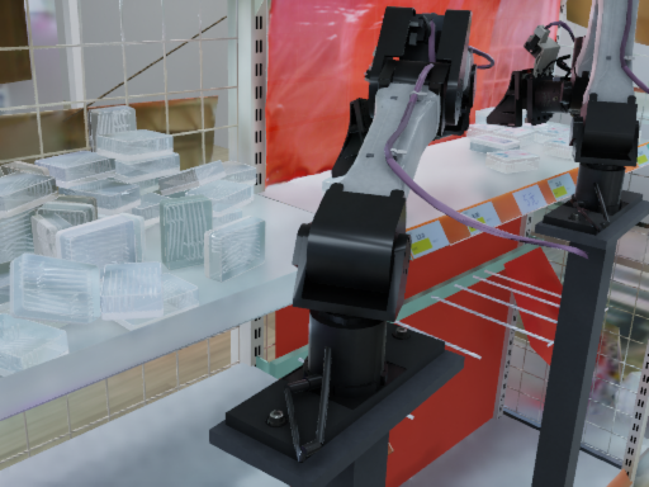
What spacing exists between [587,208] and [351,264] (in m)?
0.61

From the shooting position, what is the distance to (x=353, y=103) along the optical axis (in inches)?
43.61

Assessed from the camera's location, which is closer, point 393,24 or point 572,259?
point 393,24

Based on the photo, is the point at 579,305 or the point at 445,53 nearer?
the point at 445,53

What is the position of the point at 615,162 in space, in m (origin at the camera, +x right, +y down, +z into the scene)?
(0.401, -0.111, 1.057)

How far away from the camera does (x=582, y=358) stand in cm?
114.4

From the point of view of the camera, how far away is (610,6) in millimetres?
1058

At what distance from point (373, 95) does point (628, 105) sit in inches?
17.65

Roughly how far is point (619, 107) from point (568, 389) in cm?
42.9

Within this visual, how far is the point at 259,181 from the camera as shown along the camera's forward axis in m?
1.18

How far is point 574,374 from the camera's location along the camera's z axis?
1.16 m

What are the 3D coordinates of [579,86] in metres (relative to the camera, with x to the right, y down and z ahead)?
(0.409, -0.251, 1.227)

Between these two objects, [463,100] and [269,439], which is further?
[463,100]

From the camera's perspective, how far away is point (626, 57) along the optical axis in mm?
1044

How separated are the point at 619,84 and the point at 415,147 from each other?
0.50m

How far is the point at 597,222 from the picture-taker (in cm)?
102.2

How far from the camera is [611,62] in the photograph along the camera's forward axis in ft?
3.46

